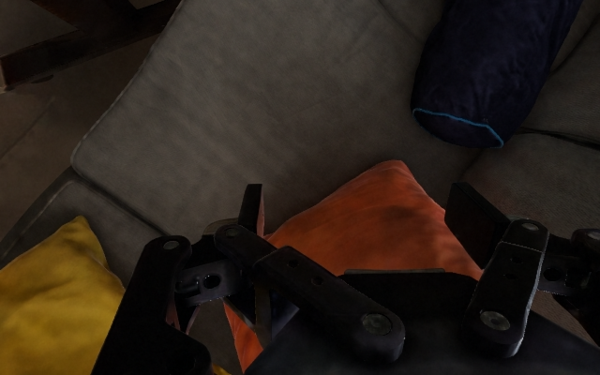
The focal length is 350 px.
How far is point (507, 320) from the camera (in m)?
0.077
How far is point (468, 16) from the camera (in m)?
0.560
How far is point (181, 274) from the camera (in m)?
0.107
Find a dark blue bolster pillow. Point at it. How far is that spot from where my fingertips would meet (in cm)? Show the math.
Where the fingertips would meet: pixel (351, 189), depth ≈ 17.4 cm
Dark blue bolster pillow: pixel (498, 55), depth ≈ 52.7 cm
Forward = object depth - fingertip depth = 52.7 - 17.4 = 35.3 cm
Right of the fingertips ≈ 27.2 cm
Down from the fingertips ≈ -19.8 cm
Total distance = sqrt(forward^2 + right^2 + down^2) = sqrt(35.3^2 + 27.2^2 + (-19.8)^2) = 48.8 cm
